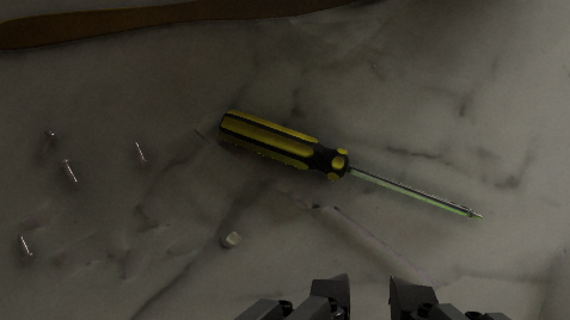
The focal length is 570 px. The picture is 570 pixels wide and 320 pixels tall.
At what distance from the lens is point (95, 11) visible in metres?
0.321

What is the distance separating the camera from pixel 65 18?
12.68 inches

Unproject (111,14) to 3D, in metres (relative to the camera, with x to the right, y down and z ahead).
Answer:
(-0.093, -0.079, 0.320)

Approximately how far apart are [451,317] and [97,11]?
0.851ft

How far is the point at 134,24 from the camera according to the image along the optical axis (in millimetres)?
319

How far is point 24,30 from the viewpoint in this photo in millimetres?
323

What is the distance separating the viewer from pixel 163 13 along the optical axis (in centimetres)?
31.9

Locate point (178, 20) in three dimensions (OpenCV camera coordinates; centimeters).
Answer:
(-5.7, -7.6, 31.8)

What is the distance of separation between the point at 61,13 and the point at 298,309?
0.807ft

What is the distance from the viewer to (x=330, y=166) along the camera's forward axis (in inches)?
11.51

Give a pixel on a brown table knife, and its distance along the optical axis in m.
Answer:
(227, 4), 0.317 m

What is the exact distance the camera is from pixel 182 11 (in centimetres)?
31.8

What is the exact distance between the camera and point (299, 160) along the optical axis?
0.294 meters

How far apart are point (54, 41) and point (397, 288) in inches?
9.19
